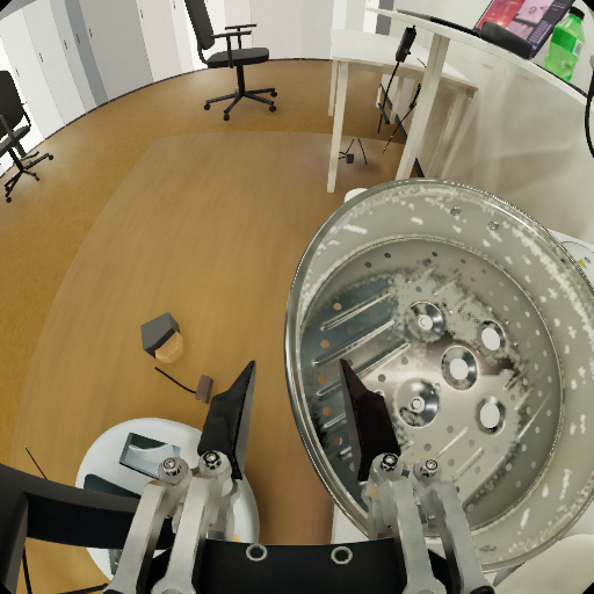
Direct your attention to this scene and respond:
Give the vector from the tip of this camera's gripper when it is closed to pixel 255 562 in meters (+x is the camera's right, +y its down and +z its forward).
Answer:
(-0.011, 0.029, -0.091)

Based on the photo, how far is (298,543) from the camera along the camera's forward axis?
65.3 cm

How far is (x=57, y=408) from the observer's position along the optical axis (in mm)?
818

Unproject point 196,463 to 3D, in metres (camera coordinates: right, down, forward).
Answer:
(-0.266, 0.442, 0.632)

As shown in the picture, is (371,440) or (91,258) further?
(91,258)

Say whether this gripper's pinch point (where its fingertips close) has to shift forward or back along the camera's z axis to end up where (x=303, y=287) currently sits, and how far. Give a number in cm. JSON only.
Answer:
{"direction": "forward", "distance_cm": 2.4}

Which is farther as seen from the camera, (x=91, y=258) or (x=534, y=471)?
(x=91, y=258)

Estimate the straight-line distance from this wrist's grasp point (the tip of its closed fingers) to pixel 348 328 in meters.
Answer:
0.103

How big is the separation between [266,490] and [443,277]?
2.729ft

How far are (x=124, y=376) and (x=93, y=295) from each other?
1.520 ft

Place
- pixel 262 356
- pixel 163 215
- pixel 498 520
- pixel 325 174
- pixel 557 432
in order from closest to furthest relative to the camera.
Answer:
pixel 498 520 → pixel 557 432 → pixel 262 356 → pixel 163 215 → pixel 325 174

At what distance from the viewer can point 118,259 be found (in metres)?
1.194

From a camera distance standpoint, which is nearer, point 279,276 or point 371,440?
point 371,440

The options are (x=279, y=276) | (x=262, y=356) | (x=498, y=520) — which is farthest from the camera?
(x=279, y=276)

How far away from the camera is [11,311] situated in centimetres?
103.1

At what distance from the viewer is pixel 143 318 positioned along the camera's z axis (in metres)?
1.040

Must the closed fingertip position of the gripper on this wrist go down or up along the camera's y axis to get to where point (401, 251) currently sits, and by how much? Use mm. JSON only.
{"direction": "up", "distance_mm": 79}

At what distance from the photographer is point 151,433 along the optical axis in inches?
26.11

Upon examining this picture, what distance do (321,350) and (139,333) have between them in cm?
102.6

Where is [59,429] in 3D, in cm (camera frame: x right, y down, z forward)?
(-96.2, 53.9, 77.6)

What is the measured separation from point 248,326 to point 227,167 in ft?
3.410

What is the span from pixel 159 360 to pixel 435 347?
0.989 meters

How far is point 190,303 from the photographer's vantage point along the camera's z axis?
3.536 ft

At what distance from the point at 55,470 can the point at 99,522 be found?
0.675m

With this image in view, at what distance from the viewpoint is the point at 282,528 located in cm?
68.0

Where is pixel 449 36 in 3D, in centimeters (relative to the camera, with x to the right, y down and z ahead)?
(20.5, -34.9, 22.5)

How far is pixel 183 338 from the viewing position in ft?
3.291
